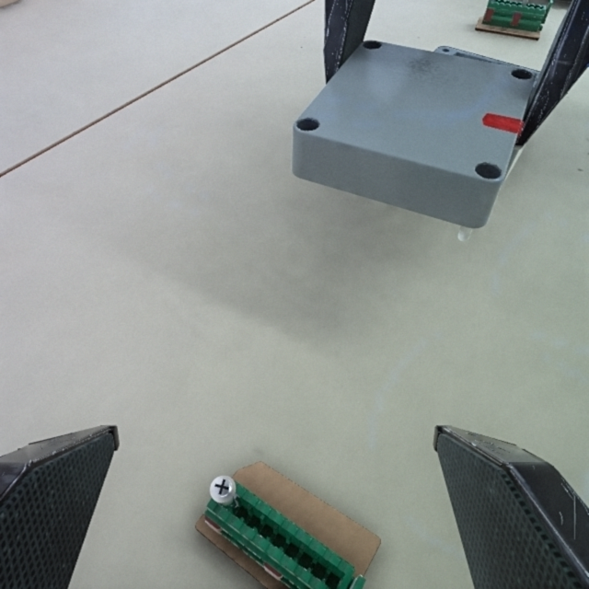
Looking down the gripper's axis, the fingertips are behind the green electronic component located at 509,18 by 34.9 centimeters.
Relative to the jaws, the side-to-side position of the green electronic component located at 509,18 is 18.5 centimeters right.
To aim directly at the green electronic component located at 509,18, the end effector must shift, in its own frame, up.
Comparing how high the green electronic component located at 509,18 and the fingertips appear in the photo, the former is higher.
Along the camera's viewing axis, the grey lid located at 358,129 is 15.9 centimeters out.
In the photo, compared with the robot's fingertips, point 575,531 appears lower.
